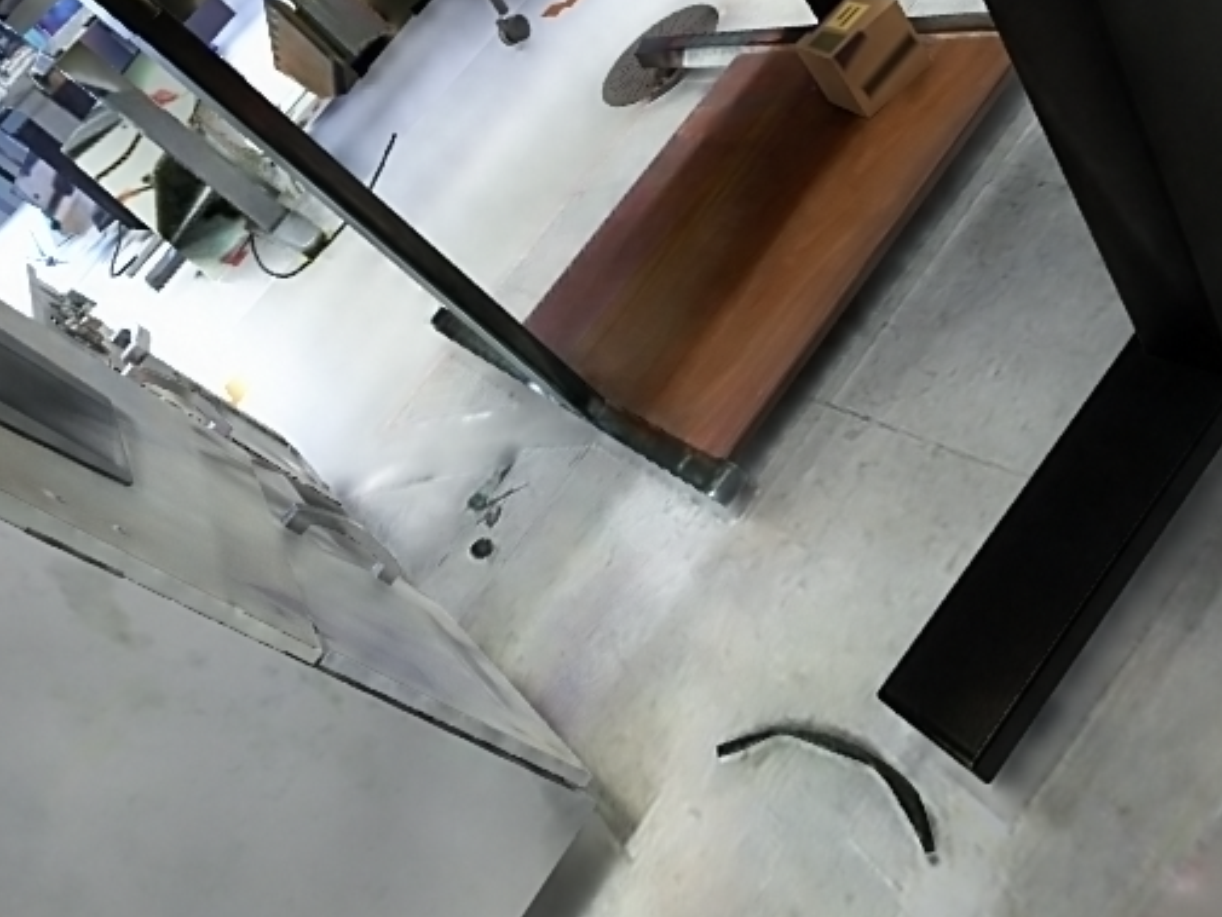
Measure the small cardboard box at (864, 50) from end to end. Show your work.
Actual size ≈ 10.3 cm
Edge pixels: (822, 89), (905, 14)
Size in pixels = √((905 − 822)² + (89 − 14)²) = 112 px
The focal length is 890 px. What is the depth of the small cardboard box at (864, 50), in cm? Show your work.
Depth = focal length × actual size / size in pixels = 890 × 10.3 / 112 = 81.8 cm
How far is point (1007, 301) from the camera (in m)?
0.686
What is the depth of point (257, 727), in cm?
43.5
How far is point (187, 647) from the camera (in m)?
0.409
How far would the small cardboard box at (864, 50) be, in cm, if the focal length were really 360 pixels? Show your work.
Depth = focal length × actual size / size in pixels = 360 × 10.3 / 112 = 33.1 cm
